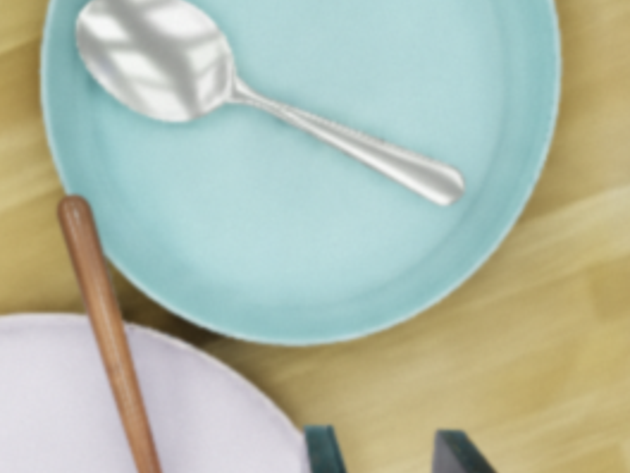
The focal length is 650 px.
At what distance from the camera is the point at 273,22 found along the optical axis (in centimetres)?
25.7

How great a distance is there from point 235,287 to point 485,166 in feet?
0.36

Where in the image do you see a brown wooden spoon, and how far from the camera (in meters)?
[108,314], 0.228 meters

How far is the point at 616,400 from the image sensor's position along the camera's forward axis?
0.29 meters

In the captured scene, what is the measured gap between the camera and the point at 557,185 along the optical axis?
282 millimetres

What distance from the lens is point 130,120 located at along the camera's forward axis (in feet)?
0.83

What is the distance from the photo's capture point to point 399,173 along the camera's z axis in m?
0.26

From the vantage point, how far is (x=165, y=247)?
258mm

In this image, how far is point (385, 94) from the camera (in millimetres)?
266

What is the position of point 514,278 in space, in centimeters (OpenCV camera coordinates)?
(8.1, 1.9, 28.3)

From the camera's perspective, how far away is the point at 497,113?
273 mm

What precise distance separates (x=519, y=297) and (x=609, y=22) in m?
0.11

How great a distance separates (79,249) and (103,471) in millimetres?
105

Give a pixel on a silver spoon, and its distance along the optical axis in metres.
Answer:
[189,53], 0.252 metres

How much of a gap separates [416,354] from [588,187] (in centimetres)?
9.6

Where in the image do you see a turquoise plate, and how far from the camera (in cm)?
(237,206), 26.1 cm

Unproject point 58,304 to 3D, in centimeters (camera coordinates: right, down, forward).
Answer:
(-10.6, 2.8, 25.6)
